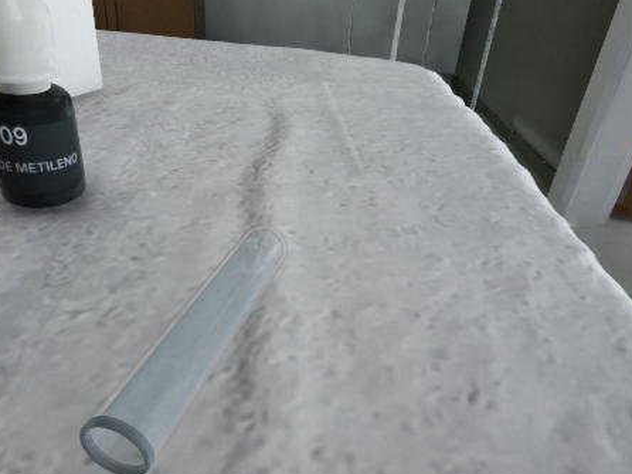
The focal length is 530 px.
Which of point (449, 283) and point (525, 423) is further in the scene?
point (449, 283)

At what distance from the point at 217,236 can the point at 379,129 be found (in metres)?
0.11

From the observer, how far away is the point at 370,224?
0.519ft

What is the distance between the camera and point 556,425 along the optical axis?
9.8 cm

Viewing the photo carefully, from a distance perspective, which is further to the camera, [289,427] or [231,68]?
[231,68]

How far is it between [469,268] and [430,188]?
0.05 meters

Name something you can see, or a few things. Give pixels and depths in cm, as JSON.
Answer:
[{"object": "clear test tube", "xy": [206, 339], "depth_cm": 9.5}]

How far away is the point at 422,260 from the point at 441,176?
0.194ft

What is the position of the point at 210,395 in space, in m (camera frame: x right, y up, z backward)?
(-0.020, -0.029, -0.098)

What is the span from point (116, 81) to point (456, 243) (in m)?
0.18

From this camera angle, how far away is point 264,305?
4.72 inches

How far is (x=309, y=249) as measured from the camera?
14.4 cm

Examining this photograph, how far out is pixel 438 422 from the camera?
97 mm

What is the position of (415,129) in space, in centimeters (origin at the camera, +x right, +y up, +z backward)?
(4.4, 4.7, -23.5)

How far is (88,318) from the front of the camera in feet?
0.37

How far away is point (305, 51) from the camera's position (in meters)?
0.34

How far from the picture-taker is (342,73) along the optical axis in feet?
1.00
